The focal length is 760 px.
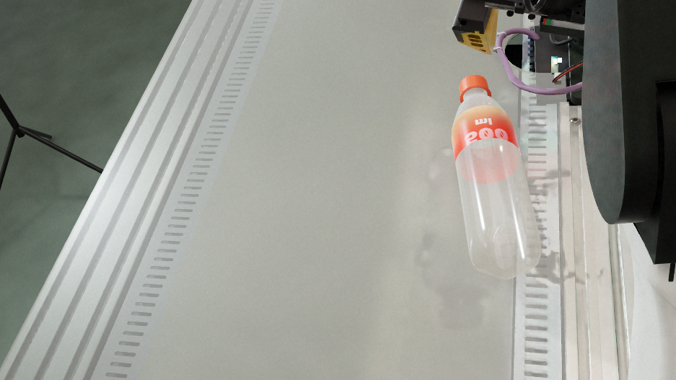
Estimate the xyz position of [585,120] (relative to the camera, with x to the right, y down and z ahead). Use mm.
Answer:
(95, -27, 295)

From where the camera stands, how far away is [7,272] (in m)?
1.857

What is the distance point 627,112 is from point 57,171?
2.047 m

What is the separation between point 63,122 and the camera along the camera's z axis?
7.344 feet

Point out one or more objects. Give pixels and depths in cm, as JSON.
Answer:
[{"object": "clear bottle", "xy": [503, 195], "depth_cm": 66.6}]

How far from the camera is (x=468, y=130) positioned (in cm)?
73.3

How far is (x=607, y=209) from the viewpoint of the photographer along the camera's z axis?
272 mm

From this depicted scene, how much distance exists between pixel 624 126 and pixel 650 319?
4.14 inches

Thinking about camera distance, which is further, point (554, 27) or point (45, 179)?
point (45, 179)

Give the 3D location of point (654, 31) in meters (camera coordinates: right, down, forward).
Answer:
(0.095, -0.048, 0.232)

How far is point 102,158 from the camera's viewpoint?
6.877 ft

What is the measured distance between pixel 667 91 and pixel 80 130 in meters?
2.147

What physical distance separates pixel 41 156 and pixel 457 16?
1812 millimetres

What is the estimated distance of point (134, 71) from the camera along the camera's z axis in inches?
93.06

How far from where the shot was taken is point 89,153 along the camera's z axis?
6.965 ft

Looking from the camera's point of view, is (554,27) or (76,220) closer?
(554,27)

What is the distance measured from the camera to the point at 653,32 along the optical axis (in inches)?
9.15
